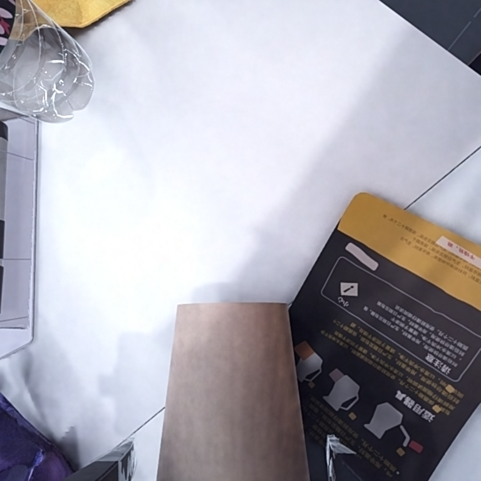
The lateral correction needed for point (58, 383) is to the left.
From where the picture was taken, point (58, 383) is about 19.5 cm away.
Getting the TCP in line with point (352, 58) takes 6.7 cm right and 18.6 cm up.
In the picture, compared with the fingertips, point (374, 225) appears higher.
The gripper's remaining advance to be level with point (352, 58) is 5.2 cm.
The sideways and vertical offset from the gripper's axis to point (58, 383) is 12.3 cm left and 1.8 cm down.
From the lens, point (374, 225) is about 14.2 cm away.
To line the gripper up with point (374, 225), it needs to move 7.1 cm right.
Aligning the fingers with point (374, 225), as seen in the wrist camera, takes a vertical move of 9.1 cm up.
